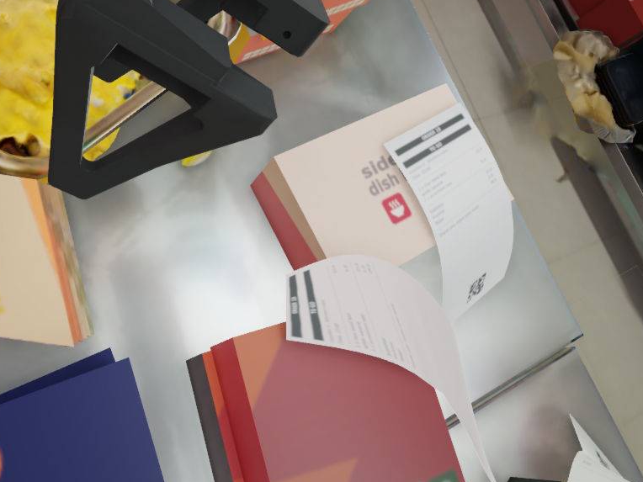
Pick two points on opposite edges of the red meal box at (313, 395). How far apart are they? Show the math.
True span ≈ 15.0 cm
Opposite edges: (228, 417), (460, 359)
Span in the image = √((460 - 228)² + (417 - 359)²) = 239 px
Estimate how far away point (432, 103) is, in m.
0.50
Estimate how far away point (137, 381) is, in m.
0.42
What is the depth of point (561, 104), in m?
1.75
